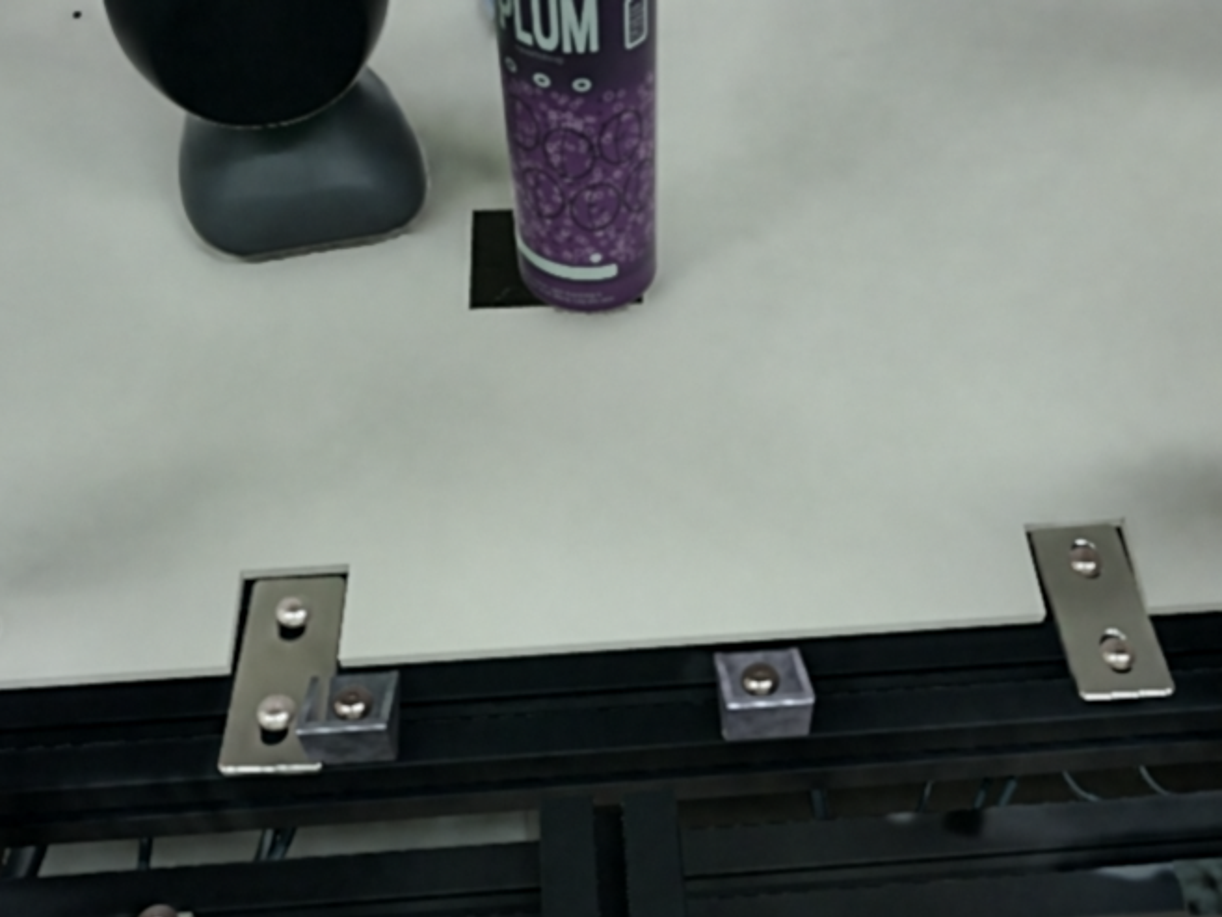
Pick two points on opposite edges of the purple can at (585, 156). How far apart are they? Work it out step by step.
Real size ≈ 5.6 cm
Opposite edges: (507, 156), (658, 156)
Apparent size = 658 − 507 = 151 px
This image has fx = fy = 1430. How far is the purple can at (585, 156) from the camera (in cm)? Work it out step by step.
Depth = focal length × real size / apparent size = 1430 × 5.6 / 151 = 53.0 cm
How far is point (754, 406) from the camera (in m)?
0.55
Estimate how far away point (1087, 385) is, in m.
0.56
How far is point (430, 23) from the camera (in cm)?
68.6
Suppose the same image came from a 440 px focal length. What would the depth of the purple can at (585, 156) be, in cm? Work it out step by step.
Depth = focal length × real size / apparent size = 440 × 5.6 / 151 = 16.3 cm
